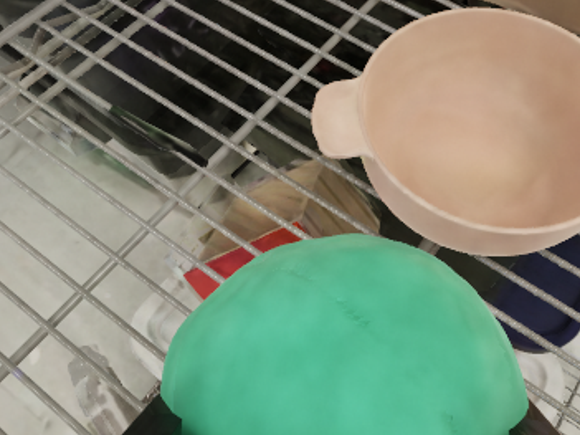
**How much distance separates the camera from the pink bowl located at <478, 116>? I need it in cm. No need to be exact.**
approx. 29 centimeters

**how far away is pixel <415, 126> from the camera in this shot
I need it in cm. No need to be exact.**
approx. 29 centimeters

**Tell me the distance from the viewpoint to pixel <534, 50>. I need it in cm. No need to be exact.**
approx. 27 centimeters

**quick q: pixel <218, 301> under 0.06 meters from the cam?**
no

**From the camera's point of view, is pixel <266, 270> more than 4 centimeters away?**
yes

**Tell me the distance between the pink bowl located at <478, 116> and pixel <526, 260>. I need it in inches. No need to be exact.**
approx. 15 inches

